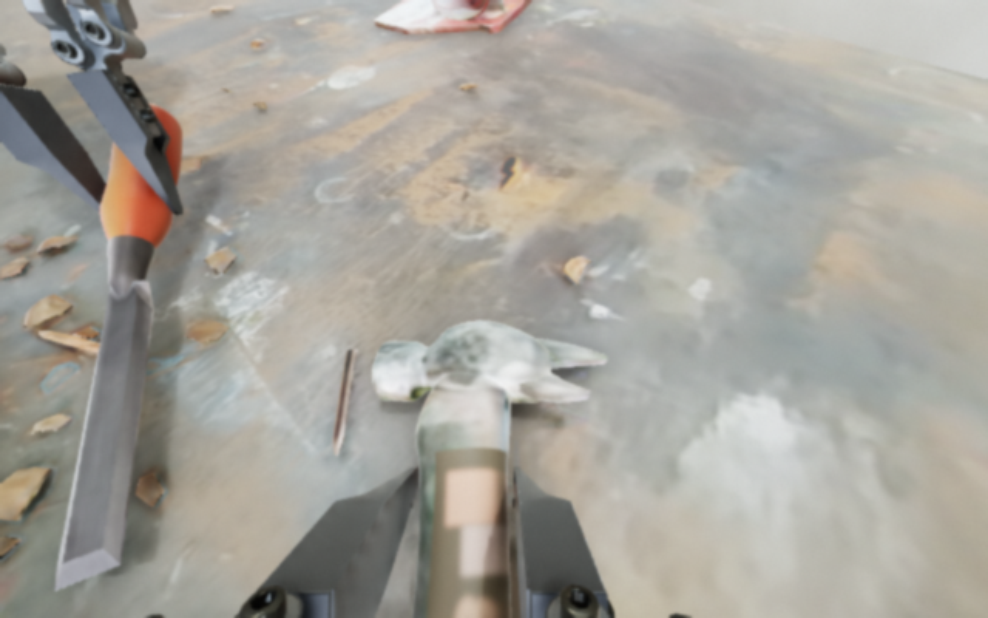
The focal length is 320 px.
<question>How far ahead of the fingertips is the wood chip at column 40, row 309, measured along the gripper's pointing direction? Report lengths in centimeters. Answer in JSON.</question>
<answer>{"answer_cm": 4.6}</answer>
<question>Is the robot's tool lined up with the thin brown rod, allowing 4cm of error? Answer in JSON.</question>
<answer>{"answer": false}</answer>
<question>left or right for the wood chip at column 40, row 309
Answer in JSON.</question>
<answer>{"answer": "left"}</answer>
<question>To aim at the orange handled chisel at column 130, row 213, where should the TCP go, across and up or down? Report lengths in centimeters. Answer in JSON. Count right and down as positive.</question>
<answer>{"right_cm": -15.8, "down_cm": -10.0}</answer>
<question>Side offset from my fingertips to the orange-brown wood chip at column 201, row 328? Report lengths in centimeters. Answer in JSON. Count right as positive.</question>
<answer>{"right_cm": -13.3}</answer>
<question>How far does the hand have to reach forward to get level with the orange-brown wood chip at column 201, row 328? Report lengths in centimeters. Answer in JSON.</question>
<answer>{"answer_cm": 4.4}</answer>
<question>Determine if the end effector, advanced 7cm along its pointing direction, would still be short of the orange handled chisel. Answer in JSON.</question>
<answer>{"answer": false}</answer>
